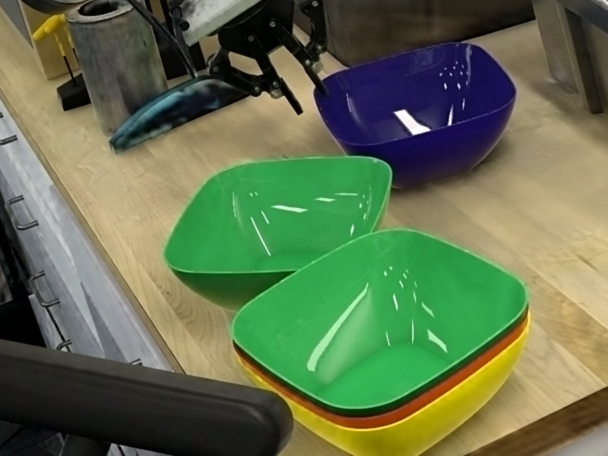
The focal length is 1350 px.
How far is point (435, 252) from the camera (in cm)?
111.7
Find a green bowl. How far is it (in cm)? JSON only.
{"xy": [383, 345], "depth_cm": 113.1}
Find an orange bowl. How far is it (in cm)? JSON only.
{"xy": [442, 388], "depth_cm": 96.4}
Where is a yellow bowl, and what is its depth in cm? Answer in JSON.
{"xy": [442, 418], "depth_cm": 98.0}
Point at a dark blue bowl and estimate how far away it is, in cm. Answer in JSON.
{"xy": [461, 106], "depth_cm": 148.8}
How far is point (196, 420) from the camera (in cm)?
58.2
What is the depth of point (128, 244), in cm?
141.2
